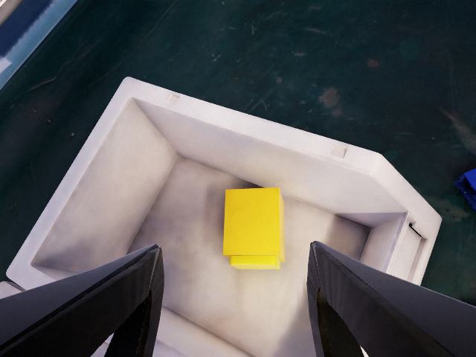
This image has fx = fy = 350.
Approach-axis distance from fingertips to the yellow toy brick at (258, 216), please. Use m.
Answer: 0.085 metres.
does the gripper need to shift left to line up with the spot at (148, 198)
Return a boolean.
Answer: True
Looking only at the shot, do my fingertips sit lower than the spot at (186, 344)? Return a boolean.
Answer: False.
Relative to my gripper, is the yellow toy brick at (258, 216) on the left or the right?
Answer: Right.
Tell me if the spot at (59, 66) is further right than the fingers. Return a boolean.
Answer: False
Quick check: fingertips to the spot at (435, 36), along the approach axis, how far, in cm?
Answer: 17.8 centimetres.
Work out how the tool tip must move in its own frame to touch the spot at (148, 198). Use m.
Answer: 0.061 metres left; 0.033 metres down; 0.130 metres forward.
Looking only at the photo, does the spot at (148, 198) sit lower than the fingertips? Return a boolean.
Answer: False.
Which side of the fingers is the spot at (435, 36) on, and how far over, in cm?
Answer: 14.4 centimetres right.
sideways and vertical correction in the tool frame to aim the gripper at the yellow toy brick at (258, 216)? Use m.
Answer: 0.013 metres right; 0.025 metres down.
